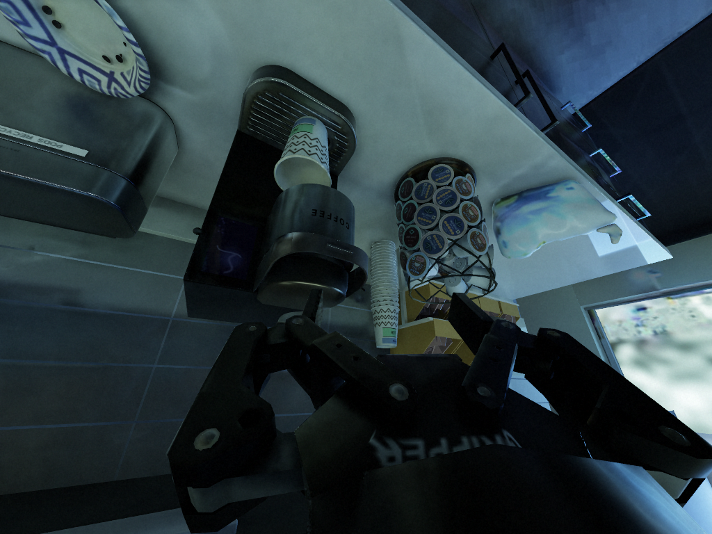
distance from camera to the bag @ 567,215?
It's roughly 53.9 centimeters from the lens.

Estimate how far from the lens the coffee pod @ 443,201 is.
I'd say 45.8 centimeters.

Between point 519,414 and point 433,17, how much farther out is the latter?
That's about 38.2 centimeters.

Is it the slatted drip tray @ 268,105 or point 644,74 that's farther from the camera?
It's point 644,74.

